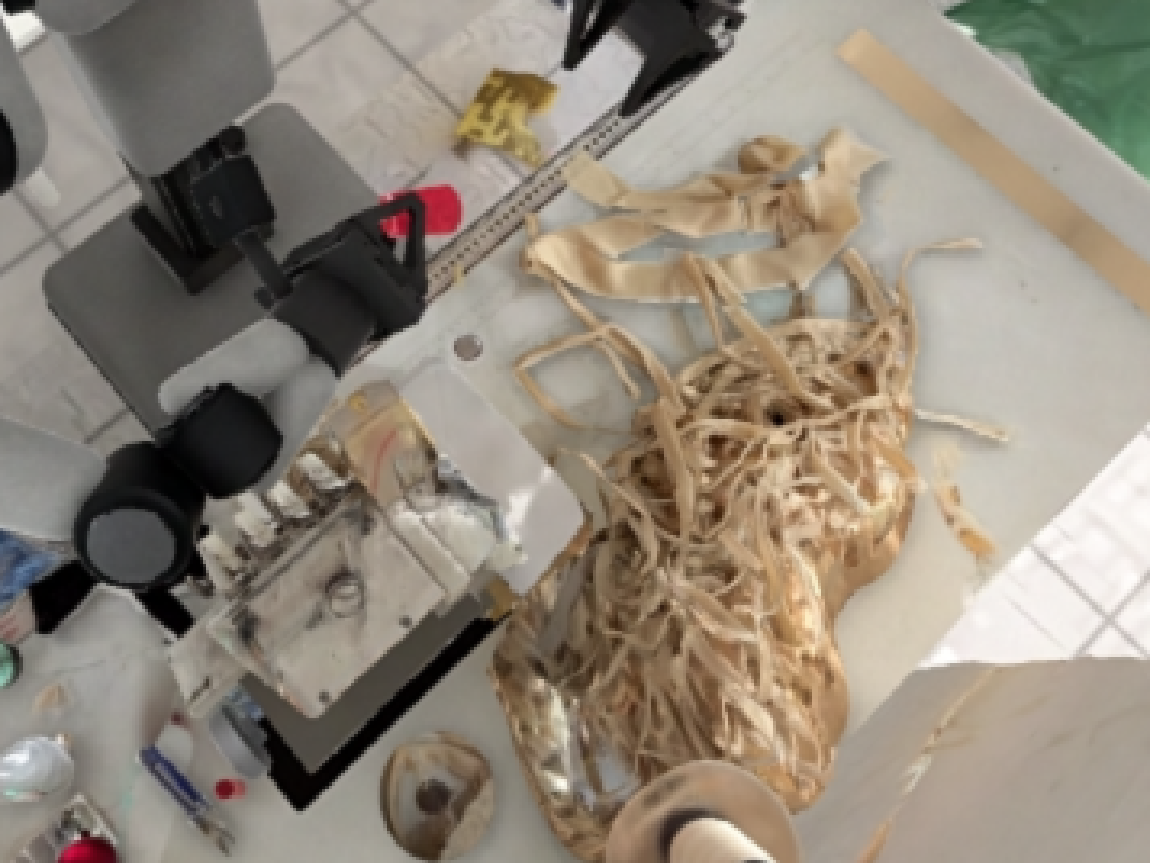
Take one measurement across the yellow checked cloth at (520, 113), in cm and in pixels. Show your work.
True size: about 13.9 cm
Edge pixels: (473, 97), (550, 124)
Size in the image = sqrt((550 - 473)^2 + (124 - 97)^2) = 82 px
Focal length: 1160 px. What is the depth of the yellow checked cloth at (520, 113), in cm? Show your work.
Depth = focal length * true size / size in the image = 1160 * 13.9 / 82 = 196.6 cm
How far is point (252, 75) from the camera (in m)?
1.096
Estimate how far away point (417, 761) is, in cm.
92.5
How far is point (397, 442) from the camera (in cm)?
80.2
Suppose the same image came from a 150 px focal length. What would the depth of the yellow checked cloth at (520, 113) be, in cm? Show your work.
Depth = focal length * true size / size in the image = 150 * 13.9 / 82 = 25.4 cm
